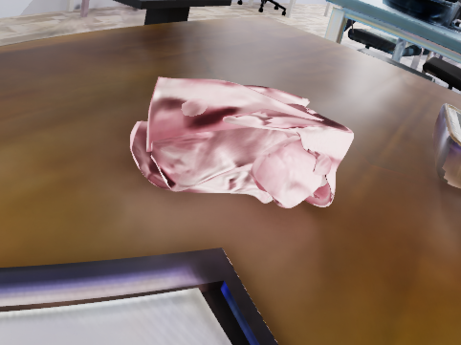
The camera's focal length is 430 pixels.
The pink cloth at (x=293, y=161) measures 2.2 inches across.
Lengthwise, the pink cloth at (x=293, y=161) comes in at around 4.2 inches.
